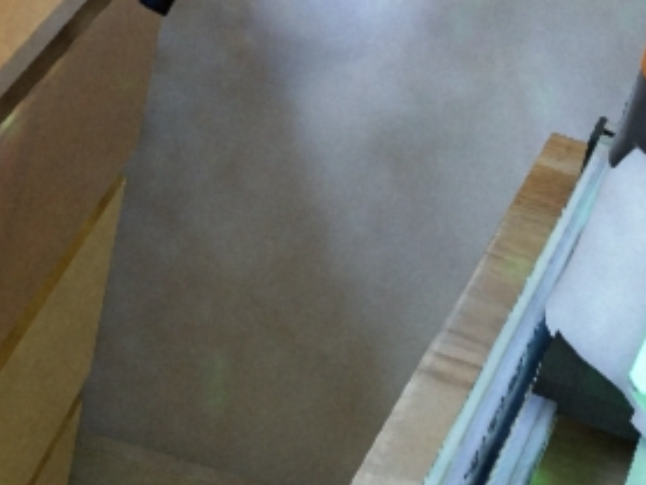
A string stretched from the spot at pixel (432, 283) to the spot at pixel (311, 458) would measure 0.22 meters.
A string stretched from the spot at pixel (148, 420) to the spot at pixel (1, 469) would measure 0.38 meters.
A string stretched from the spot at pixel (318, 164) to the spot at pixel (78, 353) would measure 0.26 meters.
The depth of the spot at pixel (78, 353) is 1.54 meters.
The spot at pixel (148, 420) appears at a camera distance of 1.72 meters.
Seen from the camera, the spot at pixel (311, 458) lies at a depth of 1.71 meters.
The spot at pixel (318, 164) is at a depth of 1.57 meters.
